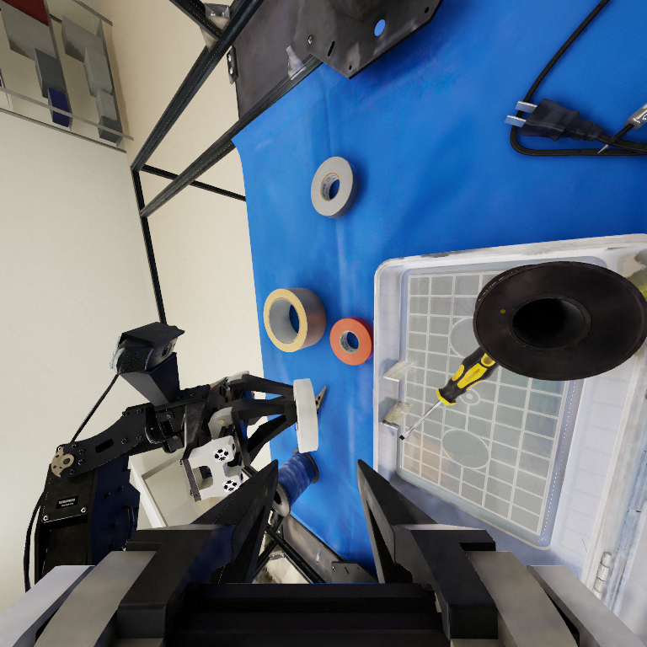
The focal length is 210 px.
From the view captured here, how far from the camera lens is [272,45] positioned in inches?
13.36

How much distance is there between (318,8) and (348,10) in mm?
62

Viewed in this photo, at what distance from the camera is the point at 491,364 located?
8.23 inches

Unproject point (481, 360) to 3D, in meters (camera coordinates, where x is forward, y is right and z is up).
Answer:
(0.214, 0.160, -0.037)

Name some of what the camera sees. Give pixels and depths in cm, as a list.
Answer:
- gray tape roll [344, 168]: 28.0 cm
- white tape roll [307, 412]: 20.0 cm
- wide tape roll [300, 300]: 33.2 cm
- red tape roll [367, 344]: 30.5 cm

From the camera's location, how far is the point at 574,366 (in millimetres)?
135

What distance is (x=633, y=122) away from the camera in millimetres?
143

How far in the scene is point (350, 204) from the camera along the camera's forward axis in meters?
0.295

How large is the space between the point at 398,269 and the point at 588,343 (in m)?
0.155

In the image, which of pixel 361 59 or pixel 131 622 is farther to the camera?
pixel 361 59

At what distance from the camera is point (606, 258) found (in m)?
0.163

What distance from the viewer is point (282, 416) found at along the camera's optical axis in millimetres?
234

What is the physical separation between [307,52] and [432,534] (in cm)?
51.8

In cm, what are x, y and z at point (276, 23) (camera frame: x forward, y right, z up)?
(32.7, -7.2, 46.5)

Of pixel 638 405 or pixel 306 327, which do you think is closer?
pixel 638 405

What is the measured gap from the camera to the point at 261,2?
0.335m

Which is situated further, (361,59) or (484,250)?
(361,59)

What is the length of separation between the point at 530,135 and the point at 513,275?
0.142m
